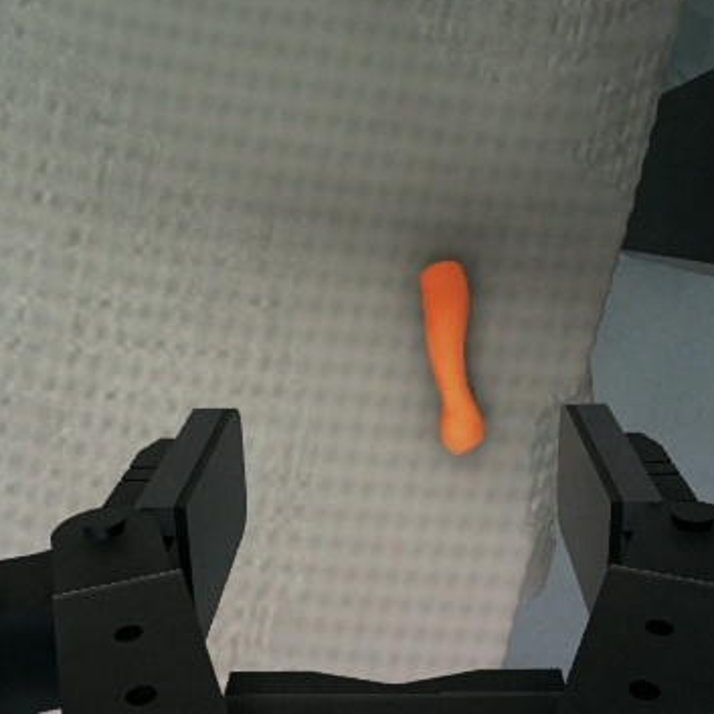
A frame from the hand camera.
### how much further does the gripper need to advance to be level with the point at x=314, y=646
(in cm) Format: JSON
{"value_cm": 18.0}

### how far do I still have to push forward to be even with the point at x=498, y=357
(in cm) Format: JSON
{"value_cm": 19.9}

### remaining fingertip advance to the point at x=251, y=33? (in cm) Format: JSON
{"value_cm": 22.1}

